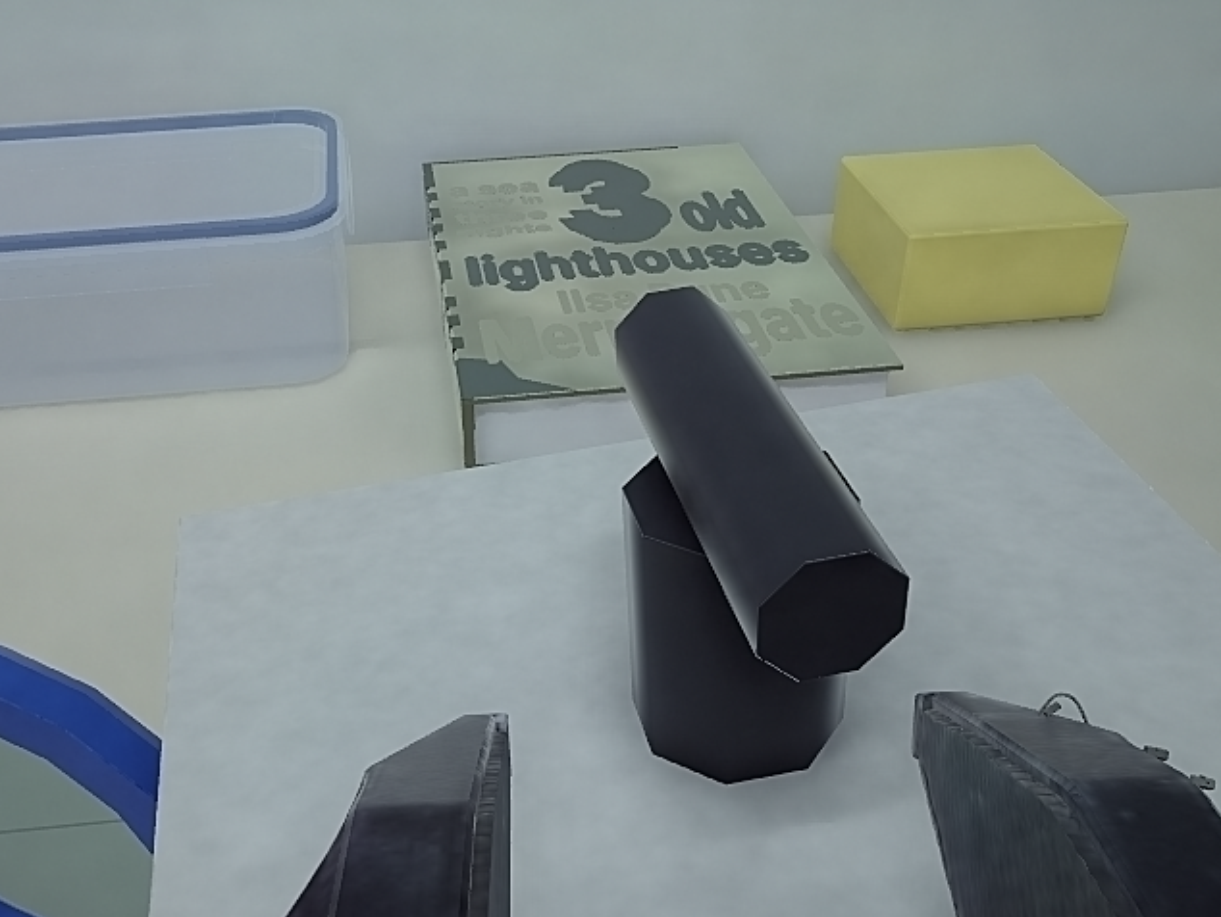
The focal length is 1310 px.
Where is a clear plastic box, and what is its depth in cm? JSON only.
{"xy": [293, 293], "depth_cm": 52.7}
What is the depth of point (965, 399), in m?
0.198
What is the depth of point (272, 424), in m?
0.528
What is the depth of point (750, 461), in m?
0.117
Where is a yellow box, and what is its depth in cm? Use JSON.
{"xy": [1035, 241], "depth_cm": 55.8}
